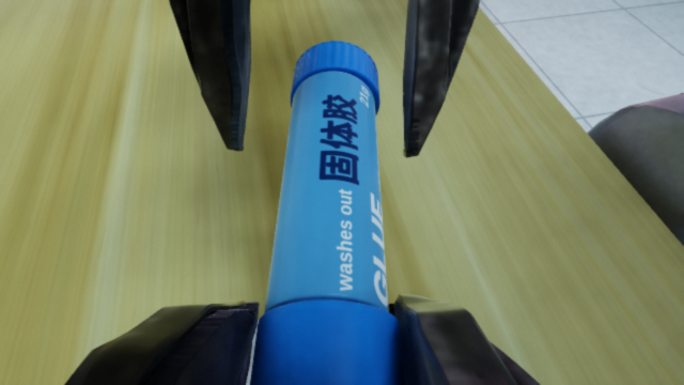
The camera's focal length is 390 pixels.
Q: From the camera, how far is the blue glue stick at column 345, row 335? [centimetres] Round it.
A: 6 cm
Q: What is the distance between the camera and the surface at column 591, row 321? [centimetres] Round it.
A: 16 cm
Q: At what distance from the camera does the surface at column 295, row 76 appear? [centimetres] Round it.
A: 11 cm
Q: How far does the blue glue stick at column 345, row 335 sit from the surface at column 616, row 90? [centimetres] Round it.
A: 169 cm
